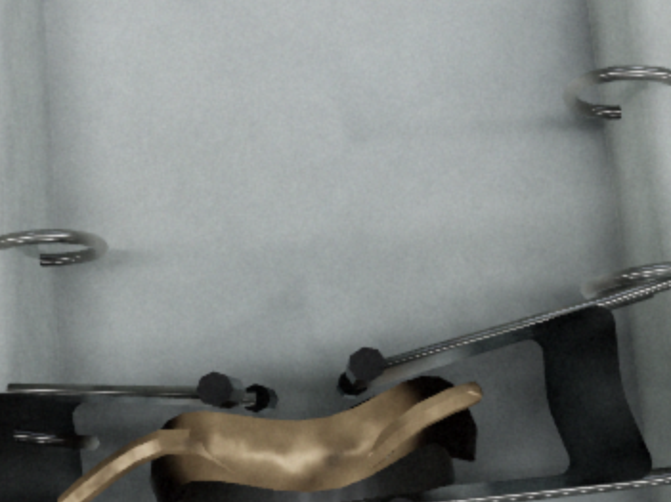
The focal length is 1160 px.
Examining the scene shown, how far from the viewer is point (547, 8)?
188 mm

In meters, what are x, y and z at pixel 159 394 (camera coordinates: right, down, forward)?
(-0.023, 0.018, 0.148)

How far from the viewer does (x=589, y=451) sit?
0.163 metres

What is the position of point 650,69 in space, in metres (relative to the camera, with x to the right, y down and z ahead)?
(0.042, -0.024, 0.156)

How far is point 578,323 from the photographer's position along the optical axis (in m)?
0.154

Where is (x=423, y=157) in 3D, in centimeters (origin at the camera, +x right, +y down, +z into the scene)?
(1.4, -1.5, 18.4)

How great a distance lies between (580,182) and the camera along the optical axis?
18.4 cm

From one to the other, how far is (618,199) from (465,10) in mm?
39

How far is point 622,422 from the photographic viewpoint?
0.142m

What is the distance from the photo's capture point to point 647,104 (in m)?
0.162

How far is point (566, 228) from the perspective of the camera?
7.18 inches

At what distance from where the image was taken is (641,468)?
0.140m

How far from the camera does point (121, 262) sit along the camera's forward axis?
18.2 centimetres

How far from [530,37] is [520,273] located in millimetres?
39

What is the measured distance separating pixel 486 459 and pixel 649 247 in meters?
0.040
